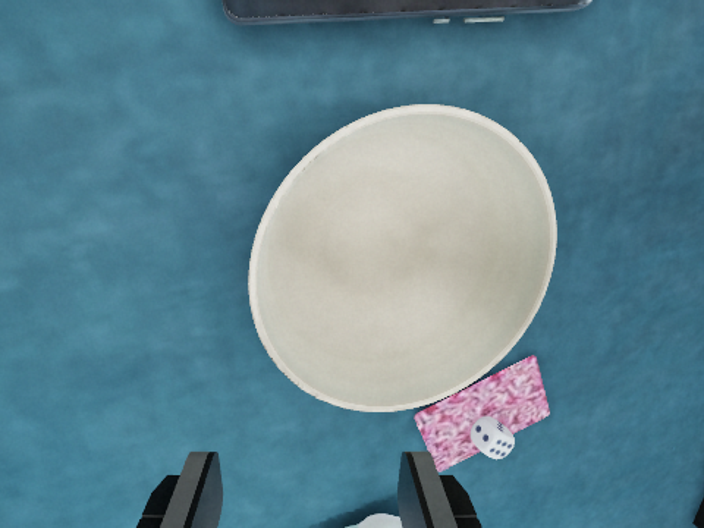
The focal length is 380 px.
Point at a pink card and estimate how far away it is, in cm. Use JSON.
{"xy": [517, 409], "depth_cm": 24.4}
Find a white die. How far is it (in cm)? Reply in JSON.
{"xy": [492, 443], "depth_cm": 22.4}
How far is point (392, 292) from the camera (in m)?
0.191
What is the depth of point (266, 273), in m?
0.145
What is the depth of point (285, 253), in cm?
16.4
